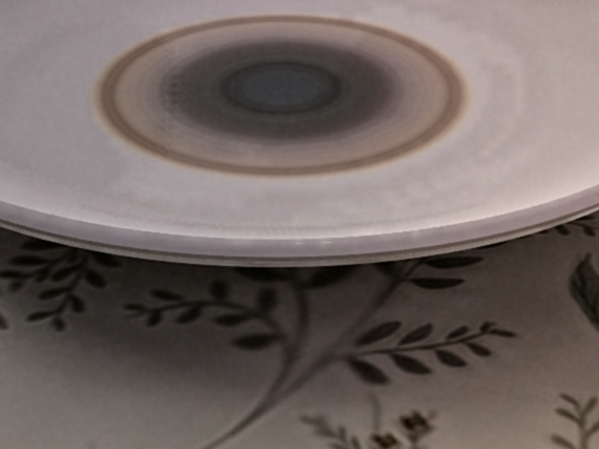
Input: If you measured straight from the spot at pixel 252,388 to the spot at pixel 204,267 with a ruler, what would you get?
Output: Around 3.9 centimeters
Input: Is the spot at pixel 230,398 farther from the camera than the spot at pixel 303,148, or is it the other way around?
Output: The spot at pixel 303,148
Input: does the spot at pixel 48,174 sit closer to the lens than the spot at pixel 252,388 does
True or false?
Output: False
